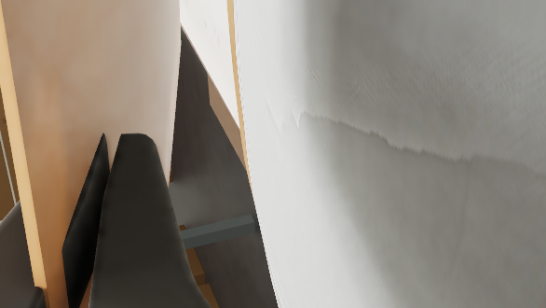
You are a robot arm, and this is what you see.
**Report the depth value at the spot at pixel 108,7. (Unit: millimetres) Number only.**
118

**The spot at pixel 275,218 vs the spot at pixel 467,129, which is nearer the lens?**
spot at pixel 467,129

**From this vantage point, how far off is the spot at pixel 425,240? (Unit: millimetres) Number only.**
193

